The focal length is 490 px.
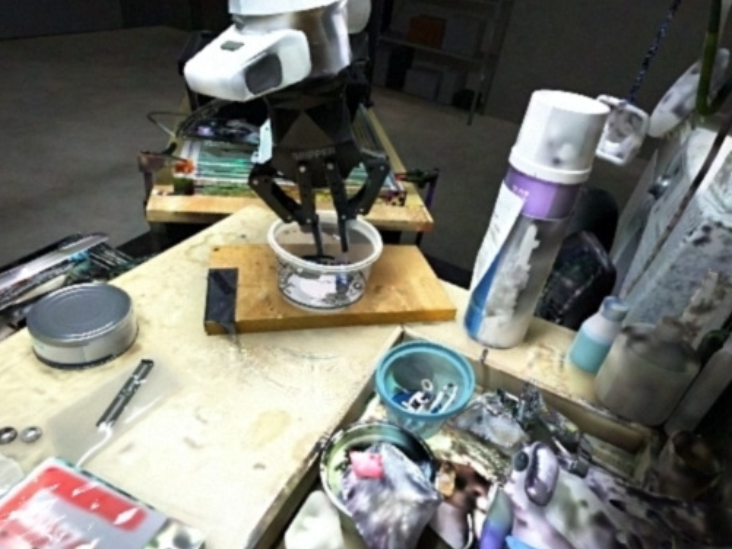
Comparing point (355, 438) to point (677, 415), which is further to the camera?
point (677, 415)

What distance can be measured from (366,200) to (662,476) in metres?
0.335

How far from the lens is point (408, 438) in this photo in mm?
375

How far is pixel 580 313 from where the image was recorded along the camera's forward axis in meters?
1.249

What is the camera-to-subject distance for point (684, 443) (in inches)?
15.27

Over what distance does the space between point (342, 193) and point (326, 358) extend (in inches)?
6.35

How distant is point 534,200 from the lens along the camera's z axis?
1.410 feet

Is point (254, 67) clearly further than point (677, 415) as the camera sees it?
No

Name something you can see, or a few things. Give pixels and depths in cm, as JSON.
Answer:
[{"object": "blue cup", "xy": [421, 406], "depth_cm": 40.8}, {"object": "tuna can", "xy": [62, 330], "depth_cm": 42.0}, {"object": "tall canister", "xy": [509, 275], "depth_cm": 47.3}, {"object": "wooden board", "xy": [233, 285], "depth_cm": 52.4}]

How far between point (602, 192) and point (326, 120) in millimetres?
1031

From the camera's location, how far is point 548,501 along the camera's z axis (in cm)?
30.5

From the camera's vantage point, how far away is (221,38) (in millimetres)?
371

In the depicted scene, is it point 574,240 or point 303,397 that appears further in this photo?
point 574,240

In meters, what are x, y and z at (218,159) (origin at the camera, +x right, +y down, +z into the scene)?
(-0.335, -0.260, 1.112)

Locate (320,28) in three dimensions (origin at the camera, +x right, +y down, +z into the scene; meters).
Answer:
(-0.032, -0.176, 0.351)

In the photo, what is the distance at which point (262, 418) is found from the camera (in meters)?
0.414

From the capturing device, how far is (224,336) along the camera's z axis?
487 millimetres

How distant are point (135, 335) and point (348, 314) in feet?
0.678
